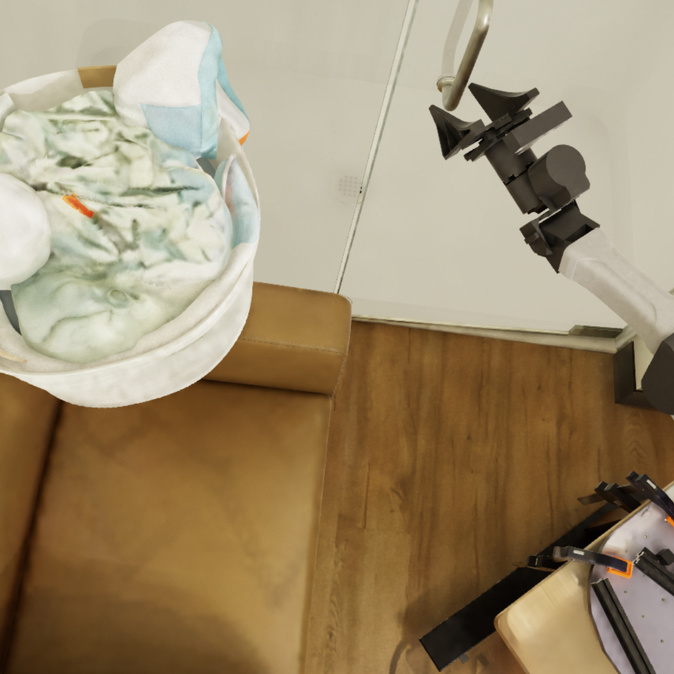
the green patterned cloth at (142, 211) z-depth - 96 centimetres
camera-to-white laundry basket at (113, 390) distance - 108 centimetres
viewer distance to the spot at (229, 255) - 97 centimetres
camera range to the spot at (134, 519) - 138 centimetres
camera range to the spot at (633, 541) - 116 centimetres
more distant: the spot at (615, 539) or the spot at (157, 179) - The spot at (615, 539)
the spot at (339, 413) depth - 200 centimetres
